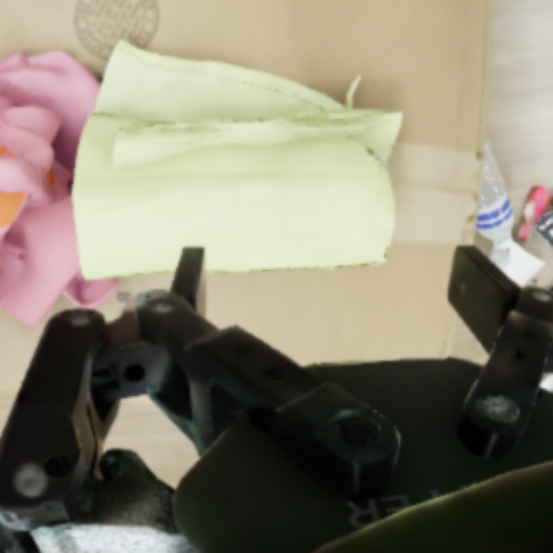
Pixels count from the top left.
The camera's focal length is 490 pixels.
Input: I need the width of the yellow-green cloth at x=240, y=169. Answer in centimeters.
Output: 15.5
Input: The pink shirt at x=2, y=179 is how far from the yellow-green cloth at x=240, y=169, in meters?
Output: 0.118
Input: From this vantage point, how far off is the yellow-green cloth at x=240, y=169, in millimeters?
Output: 231
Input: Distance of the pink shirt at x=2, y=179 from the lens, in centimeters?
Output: 21.8
